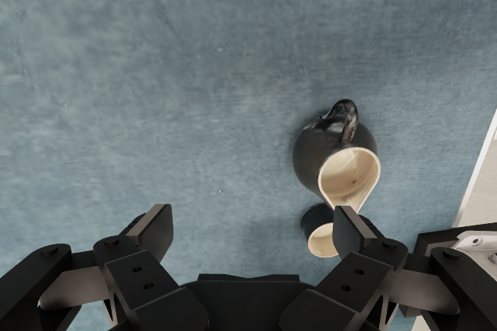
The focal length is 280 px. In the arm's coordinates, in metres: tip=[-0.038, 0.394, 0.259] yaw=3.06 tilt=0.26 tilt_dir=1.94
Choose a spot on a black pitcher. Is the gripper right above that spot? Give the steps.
Black pitcher: pixel (340, 159)
Where the gripper would land: (238, 121)
Offset right in the picture ≈ 0.119 m
Offset up in the picture ≈ -0.048 m
Picture right, in the arm's axes = (cos(yaw), sin(yaw)) = (cos(3.06), sin(3.06)) = (-0.997, 0.082)
Picture up, in the arm's axes = (-sin(yaw), cos(yaw)) = (-0.082, -0.997)
Move = offset right × picture right + offset up × picture up = 0.119 × (-0.997, 0.082) + (-0.048) × (-0.082, -0.997) = (-0.115, 0.058) m
Target = tip + move = (-0.038, 0.394) + (-0.115, 0.058) = (-0.153, 0.452) m
Distance to move = √((-0.115)² + 0.058²) = 0.129 m
Lined up (within 0.02 m)? 0.129 ≥ 0.02, so no
